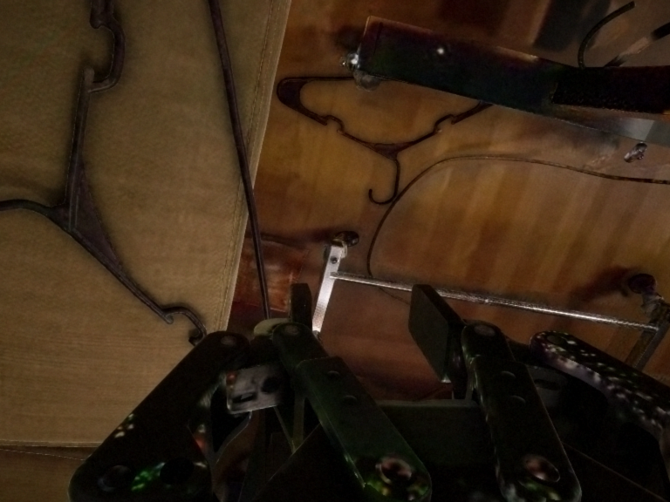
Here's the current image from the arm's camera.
Determine whether pixel [669, 494] or the dark clothes hanger at [72, 211] is closer to the camera.
a. pixel [669, 494]
b. the dark clothes hanger at [72, 211]
-> a
How far away does the metal rack at [640, 283] sit from the point where this was shot?
a. 97 cm
b. 172 cm
-> a
how far pixel [153, 435] from pixel [434, 311]
a. 23 cm
b. 10 cm
c. 15 cm
-> b
